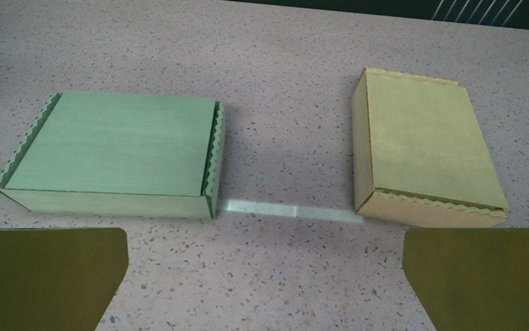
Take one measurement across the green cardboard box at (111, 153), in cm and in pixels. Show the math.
Actual size ≈ 15.7 cm
Edges: (16, 149), (222, 159)
Apparent size = √((222 − 16)² + (159 − 149)²) = 206 px
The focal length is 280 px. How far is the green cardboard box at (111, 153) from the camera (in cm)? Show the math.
Depth = focal length × actual size / apparent size = 280 × 15.7 / 206 = 21.3 cm
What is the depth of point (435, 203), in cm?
20.6
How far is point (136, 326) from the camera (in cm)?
18.9
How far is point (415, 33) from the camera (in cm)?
41.4
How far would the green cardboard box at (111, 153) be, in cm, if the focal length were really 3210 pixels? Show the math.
Depth = focal length × actual size / apparent size = 3210 × 15.7 / 206 = 244.6 cm
